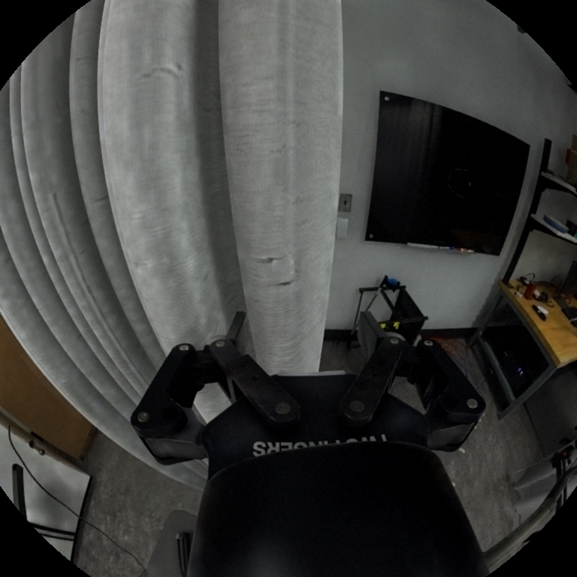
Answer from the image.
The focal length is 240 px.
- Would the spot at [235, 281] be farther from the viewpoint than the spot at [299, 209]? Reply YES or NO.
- YES
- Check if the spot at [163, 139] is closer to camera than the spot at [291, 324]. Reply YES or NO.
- YES
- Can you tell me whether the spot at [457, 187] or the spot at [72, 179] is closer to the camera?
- the spot at [72, 179]
